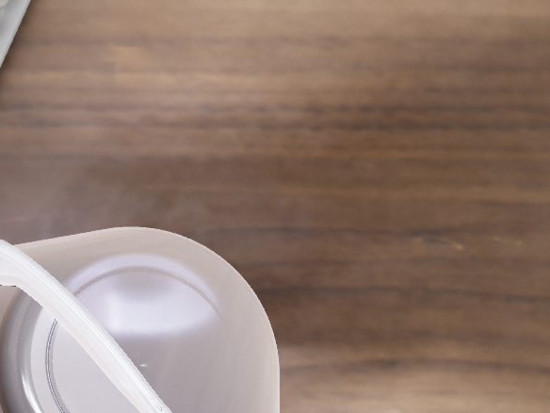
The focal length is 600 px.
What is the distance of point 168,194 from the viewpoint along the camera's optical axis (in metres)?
0.162

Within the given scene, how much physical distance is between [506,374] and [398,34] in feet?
0.318

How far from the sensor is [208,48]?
160 mm

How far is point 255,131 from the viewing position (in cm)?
16.1

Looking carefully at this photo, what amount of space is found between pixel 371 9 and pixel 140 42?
0.062 m

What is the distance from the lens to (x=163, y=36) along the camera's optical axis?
16.0 centimetres

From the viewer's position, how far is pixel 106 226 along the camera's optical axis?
163mm

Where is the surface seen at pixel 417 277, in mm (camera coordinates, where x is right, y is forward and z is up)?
(39, 163, -19)

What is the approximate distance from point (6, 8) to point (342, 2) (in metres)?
0.087

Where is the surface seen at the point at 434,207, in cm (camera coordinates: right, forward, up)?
(4.3, 16.2, 0.0)

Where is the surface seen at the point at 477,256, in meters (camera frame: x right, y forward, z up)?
(0.055, 0.163, -0.014)

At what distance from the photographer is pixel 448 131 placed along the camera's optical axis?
0.161 meters

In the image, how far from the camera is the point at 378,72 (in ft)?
0.525

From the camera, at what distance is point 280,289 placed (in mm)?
164

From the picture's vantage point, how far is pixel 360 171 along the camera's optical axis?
162 millimetres

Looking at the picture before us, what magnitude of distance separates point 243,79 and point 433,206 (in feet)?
0.202
